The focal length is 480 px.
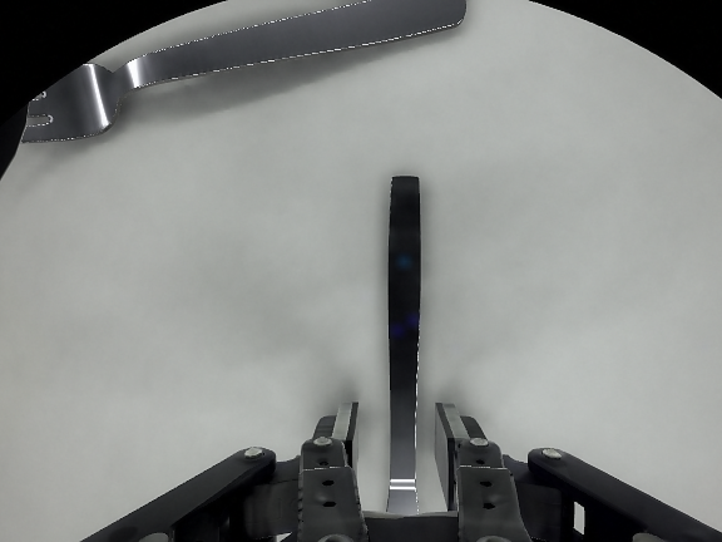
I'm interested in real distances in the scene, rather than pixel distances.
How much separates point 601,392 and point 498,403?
0.04 m

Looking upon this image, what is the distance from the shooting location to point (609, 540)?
0.335ft

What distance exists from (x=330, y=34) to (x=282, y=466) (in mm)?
141

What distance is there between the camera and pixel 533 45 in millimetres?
171

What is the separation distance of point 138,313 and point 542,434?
15.7 cm

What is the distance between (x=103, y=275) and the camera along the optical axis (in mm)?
182

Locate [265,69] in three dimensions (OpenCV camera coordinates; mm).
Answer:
(-35, -73, 176)

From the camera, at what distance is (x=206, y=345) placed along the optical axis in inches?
7.12

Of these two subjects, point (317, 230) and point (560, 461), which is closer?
point (560, 461)

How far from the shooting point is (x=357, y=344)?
0.18m

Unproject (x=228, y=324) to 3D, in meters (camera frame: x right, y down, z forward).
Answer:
(-0.049, 0.020, 0.180)

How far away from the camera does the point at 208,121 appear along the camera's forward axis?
0.584 feet

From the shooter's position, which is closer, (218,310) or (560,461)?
(560,461)

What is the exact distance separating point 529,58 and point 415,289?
0.307ft

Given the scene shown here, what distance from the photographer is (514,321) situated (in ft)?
0.57

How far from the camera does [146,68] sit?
16.6cm
